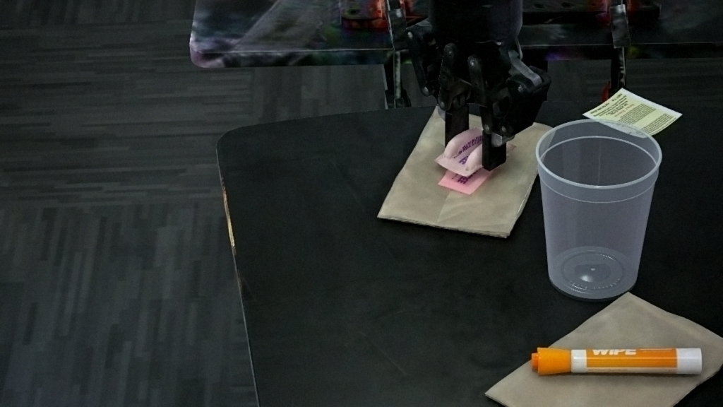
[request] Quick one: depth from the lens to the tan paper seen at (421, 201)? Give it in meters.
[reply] 1.63
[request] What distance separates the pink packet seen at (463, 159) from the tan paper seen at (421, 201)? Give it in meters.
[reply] 0.05
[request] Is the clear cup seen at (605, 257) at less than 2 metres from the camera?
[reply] Yes
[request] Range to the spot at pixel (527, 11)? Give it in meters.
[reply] 1.92
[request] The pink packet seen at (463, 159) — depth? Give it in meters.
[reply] 1.65
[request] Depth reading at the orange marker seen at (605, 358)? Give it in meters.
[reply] 1.44
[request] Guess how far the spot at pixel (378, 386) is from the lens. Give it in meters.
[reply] 1.45
